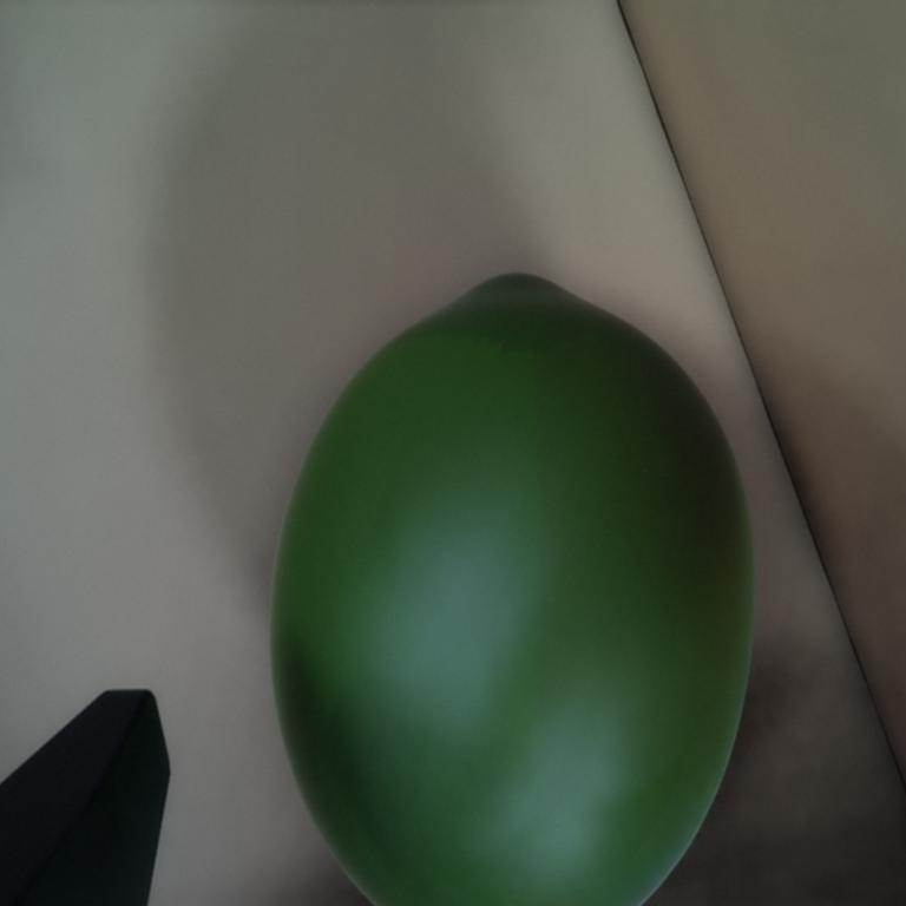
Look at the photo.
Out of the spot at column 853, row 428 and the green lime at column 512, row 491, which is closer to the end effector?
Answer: the green lime at column 512, row 491
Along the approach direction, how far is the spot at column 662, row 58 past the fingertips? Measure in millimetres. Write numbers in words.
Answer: one hundred millimetres
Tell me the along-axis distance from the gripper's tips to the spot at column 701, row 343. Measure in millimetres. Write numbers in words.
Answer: eighty-five millimetres
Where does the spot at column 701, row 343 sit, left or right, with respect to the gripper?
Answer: right
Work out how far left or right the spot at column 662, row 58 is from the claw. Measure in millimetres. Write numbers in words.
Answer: right by nineteen millimetres
